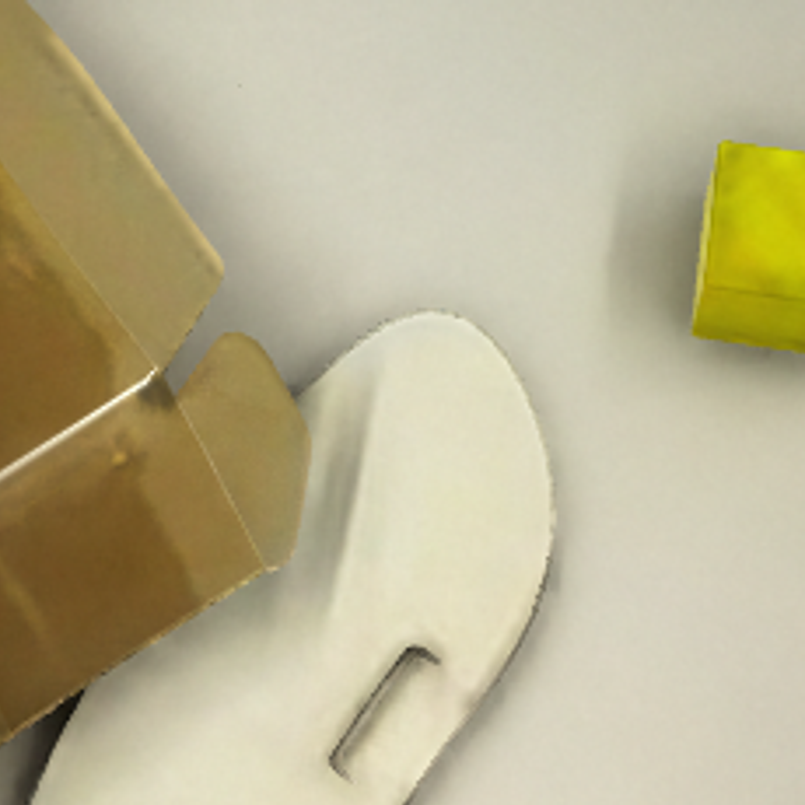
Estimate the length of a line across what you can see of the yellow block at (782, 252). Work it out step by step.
Real size ≈ 3.8 cm
Endpoints: (769, 346), (797, 151)
Size in the image = √((797 - 769)² + (346 - 151)²) = 197 px
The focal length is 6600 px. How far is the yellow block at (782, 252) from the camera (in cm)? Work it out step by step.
Distance from the camera = focal length · real size / size in the image = 6600 · 3.8 / 197 = 127.3 cm
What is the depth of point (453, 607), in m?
1.23
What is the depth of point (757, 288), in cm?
122.1
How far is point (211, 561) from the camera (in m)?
1.20
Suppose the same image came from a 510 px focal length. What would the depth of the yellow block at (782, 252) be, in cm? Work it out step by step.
Distance from the camera = focal length · real size / size in the image = 510 · 3.8 / 197 = 9.8 cm
